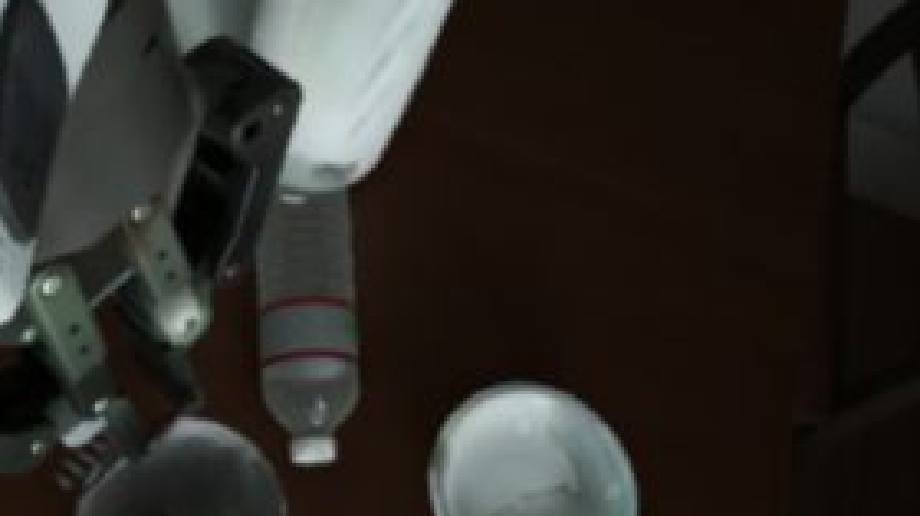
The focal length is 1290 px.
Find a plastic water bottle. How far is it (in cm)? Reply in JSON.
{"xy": [310, 264], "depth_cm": 83.8}
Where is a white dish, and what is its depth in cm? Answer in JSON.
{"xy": [527, 474], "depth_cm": 84.7}
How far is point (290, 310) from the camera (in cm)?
82.8
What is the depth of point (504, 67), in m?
1.004
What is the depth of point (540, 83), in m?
1.004
